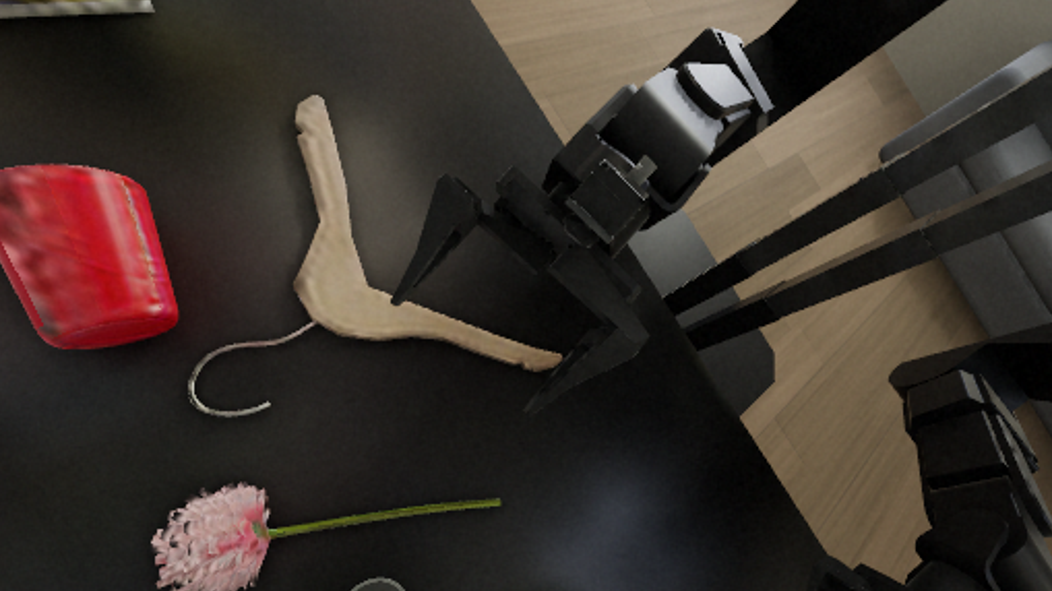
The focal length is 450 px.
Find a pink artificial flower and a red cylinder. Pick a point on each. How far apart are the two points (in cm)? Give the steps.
Pink artificial flower: pixel (195, 536), depth ≈ 26.8 cm
Red cylinder: pixel (60, 240), depth ≈ 24.9 cm
Offset in the image plane ≈ 18.1 cm
Depth offset = 26.8 − 24.9 = 1.9 cm
Distance = √(offset in the image plane² + depth offset²) = √(18.1² + 1.9²) = 18.2 cm
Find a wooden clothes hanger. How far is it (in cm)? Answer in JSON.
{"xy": [339, 286], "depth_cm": 35.9}
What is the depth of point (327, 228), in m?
0.366
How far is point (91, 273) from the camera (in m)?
0.255
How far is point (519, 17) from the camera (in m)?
1.517
